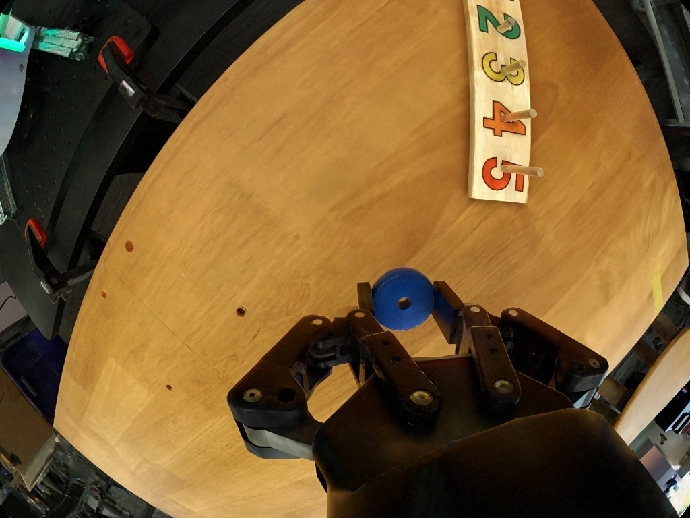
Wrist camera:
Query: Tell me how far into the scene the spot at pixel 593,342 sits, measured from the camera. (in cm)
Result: ~27.1cm
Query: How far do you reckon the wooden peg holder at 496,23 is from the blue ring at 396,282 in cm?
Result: ~22.9cm
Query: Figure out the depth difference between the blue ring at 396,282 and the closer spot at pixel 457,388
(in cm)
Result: ~7.5cm
